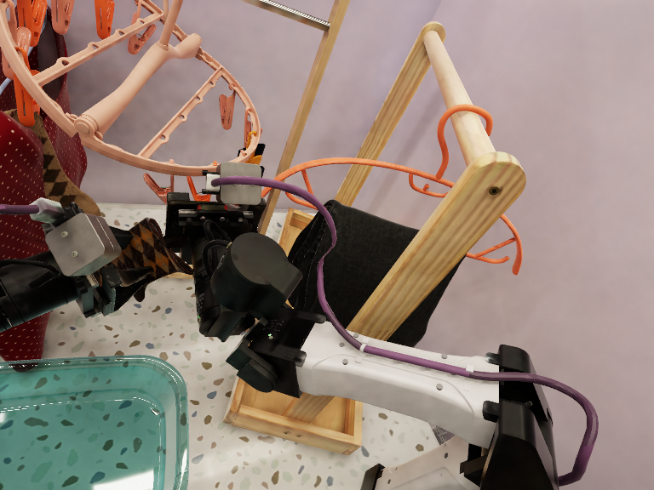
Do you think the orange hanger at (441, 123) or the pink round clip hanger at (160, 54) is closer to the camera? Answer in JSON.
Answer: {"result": "orange hanger"}
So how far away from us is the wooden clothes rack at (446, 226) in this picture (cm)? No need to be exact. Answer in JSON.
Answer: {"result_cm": 34}
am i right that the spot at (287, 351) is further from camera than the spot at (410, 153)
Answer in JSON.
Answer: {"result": false}
